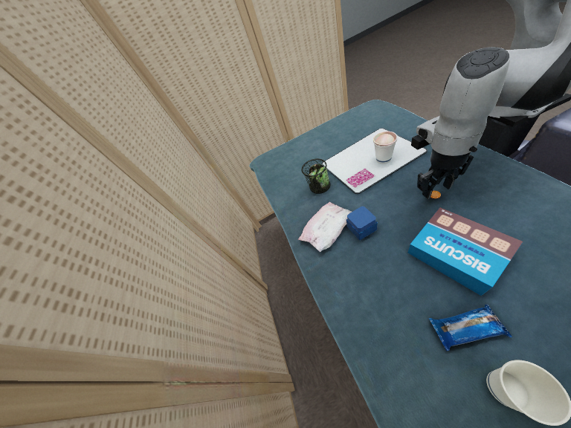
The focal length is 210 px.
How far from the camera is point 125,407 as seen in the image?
0.304 m

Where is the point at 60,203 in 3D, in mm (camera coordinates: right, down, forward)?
(-377, -18, 352)

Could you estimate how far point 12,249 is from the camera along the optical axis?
267 mm

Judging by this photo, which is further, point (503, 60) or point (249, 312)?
point (249, 312)

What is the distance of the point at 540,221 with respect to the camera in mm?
509

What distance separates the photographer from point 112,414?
0.289m

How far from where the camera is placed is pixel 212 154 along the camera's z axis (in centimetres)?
116.0

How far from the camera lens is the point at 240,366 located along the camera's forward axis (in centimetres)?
65.9

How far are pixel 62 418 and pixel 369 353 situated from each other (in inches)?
19.33

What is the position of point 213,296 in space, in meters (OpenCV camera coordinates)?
(-0.240, 0.272, 0.696)

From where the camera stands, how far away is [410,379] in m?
0.412

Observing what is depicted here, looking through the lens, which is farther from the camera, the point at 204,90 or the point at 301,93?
the point at 301,93

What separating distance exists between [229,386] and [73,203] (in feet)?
1.820

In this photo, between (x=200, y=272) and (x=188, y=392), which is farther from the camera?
(x=200, y=272)

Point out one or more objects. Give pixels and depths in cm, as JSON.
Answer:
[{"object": "white paper cup", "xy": [520, 380], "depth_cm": 36.4}, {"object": "blue cookie box", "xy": [462, 250], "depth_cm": 47.1}, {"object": "black mesh pen holder", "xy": [314, 191], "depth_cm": 78.6}, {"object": "pink patterned rectangle", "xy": [356, 183], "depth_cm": 74.2}, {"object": "blue block", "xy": [363, 227], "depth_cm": 57.9}, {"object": "whiteboard", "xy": [346, 164], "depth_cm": 81.6}]

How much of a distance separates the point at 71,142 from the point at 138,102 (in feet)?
1.321

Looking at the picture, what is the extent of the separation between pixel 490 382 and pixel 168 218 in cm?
82.0

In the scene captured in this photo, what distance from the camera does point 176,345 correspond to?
0.451 meters
